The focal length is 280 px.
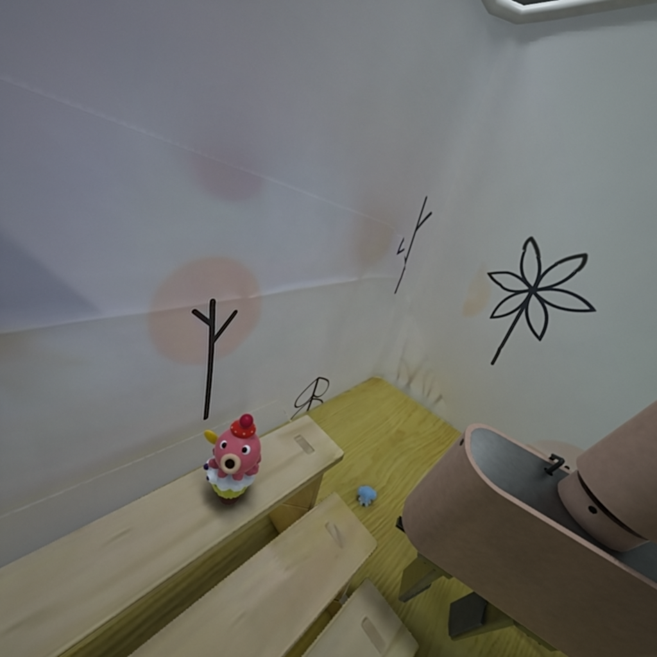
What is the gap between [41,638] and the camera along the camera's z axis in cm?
14.1

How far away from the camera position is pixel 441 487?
181 mm

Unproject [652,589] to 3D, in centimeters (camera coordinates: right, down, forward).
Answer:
(15.8, 12.7, 13.5)

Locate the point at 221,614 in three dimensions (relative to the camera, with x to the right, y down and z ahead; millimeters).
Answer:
(-78, 209, 203)

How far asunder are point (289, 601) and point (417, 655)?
176 millimetres

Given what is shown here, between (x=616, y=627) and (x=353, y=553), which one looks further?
(x=353, y=553)

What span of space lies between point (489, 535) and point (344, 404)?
1.375 ft

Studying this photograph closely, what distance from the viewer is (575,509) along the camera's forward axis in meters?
0.153

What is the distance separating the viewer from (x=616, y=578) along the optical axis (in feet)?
0.462

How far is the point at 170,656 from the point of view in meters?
0.182

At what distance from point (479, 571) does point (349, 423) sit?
1.178 ft

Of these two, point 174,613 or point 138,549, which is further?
point 174,613

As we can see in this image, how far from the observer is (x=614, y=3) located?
0.320 m

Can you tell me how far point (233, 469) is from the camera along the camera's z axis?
0.590ft

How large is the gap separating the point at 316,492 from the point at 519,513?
0.182m

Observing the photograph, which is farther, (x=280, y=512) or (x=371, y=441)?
(x=371, y=441)

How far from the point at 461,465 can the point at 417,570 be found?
154mm

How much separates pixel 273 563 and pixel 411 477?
290mm

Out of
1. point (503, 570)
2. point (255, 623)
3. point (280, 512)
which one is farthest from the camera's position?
point (280, 512)

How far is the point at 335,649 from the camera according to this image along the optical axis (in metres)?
0.238

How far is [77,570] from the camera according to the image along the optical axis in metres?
0.165

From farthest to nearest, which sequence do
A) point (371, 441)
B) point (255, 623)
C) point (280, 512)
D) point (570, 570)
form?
point (371, 441) > point (280, 512) > point (255, 623) > point (570, 570)

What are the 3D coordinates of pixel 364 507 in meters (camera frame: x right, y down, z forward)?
(0.051, 0.256, 0.398)
